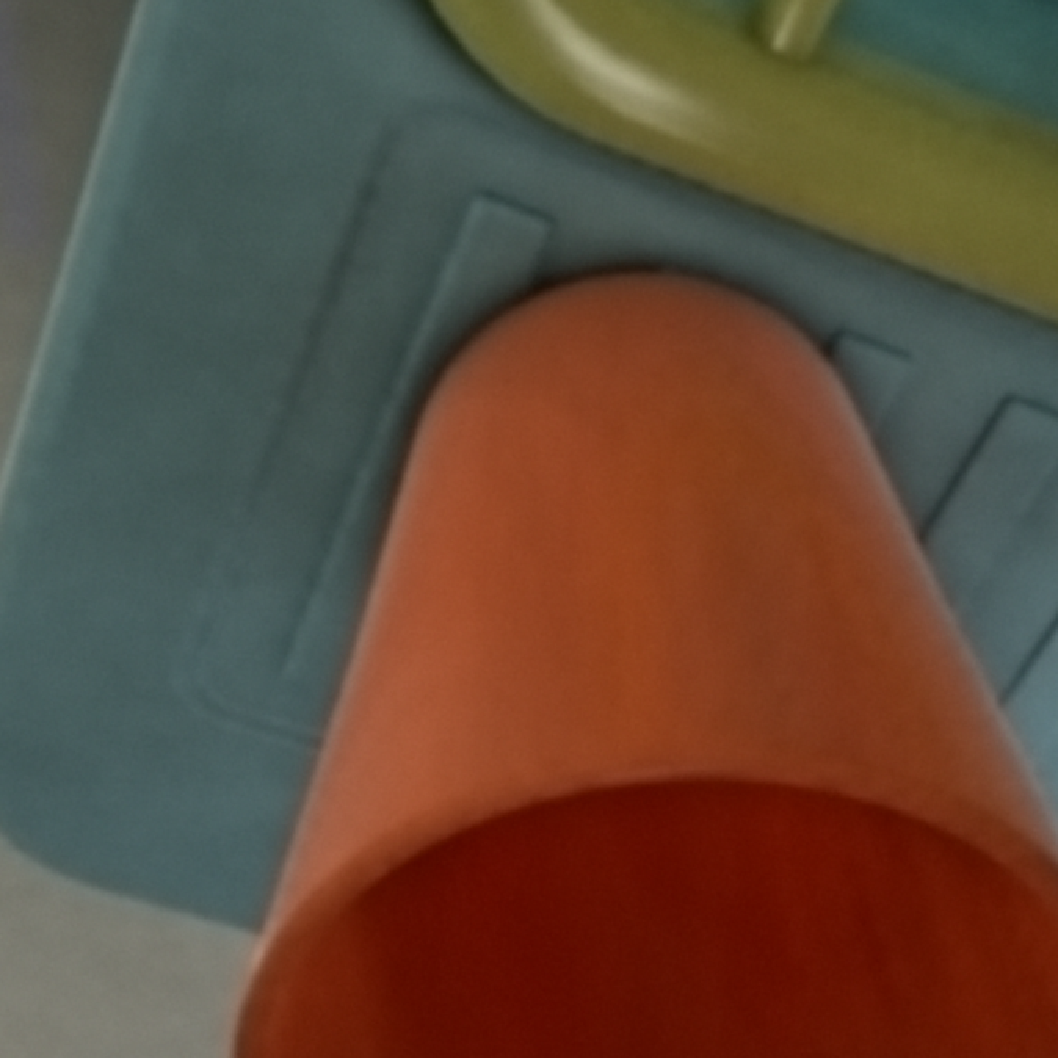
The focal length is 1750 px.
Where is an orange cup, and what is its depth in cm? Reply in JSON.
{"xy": [644, 807], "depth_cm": 12.0}
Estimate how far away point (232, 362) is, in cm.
12.2
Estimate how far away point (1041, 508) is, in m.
0.130
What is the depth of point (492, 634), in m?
0.080
